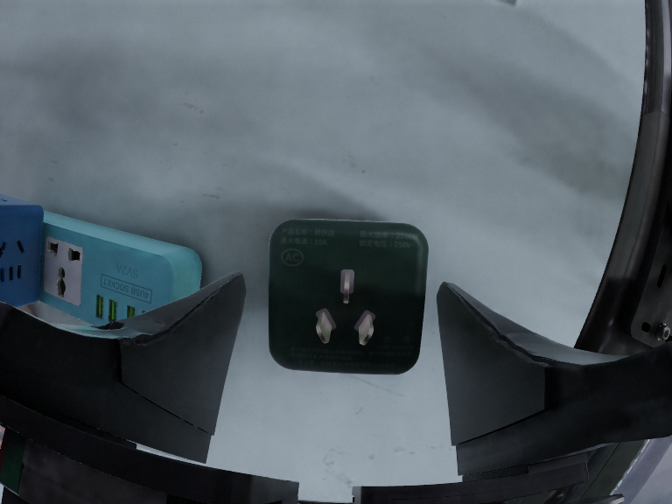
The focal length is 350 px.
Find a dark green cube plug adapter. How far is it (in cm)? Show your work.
Location: (353, 322)
Edges: (268, 293), (425, 300)
Size in the image = sqrt((425 - 268)^2 + (300 - 293)^2) = 157 px
True size: about 5.6 cm
Distance from the camera = focal length * true size / size in the image = 350 * 5.6 / 157 = 12.5 cm
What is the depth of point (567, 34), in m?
0.158
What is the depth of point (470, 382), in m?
0.101
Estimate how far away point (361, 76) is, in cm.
16.8
